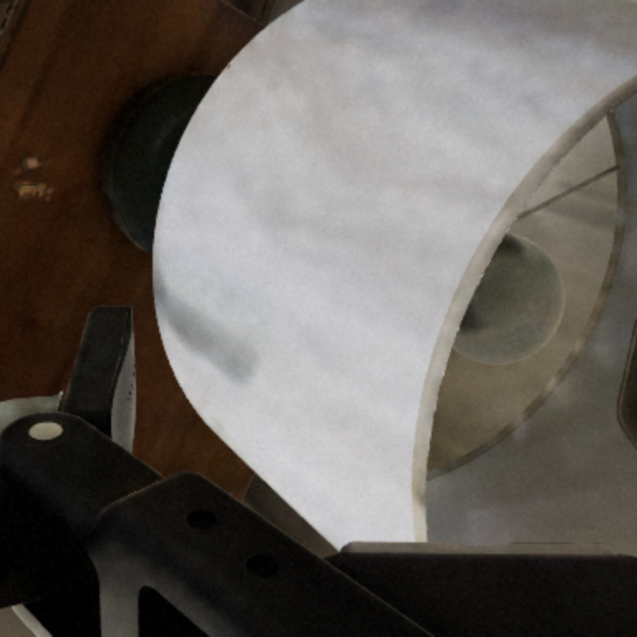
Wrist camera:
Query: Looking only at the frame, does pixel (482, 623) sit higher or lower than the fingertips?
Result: lower
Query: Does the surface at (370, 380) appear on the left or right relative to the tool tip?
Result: right
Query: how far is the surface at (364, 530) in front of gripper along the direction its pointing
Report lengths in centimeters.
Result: 10.2 centimeters
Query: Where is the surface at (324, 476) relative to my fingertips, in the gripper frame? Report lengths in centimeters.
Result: right by 0.8 centimeters, then down by 11.7 centimeters, then forward by 12.3 centimeters
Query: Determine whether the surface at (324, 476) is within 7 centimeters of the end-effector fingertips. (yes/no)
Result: no
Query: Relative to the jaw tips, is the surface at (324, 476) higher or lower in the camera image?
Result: lower
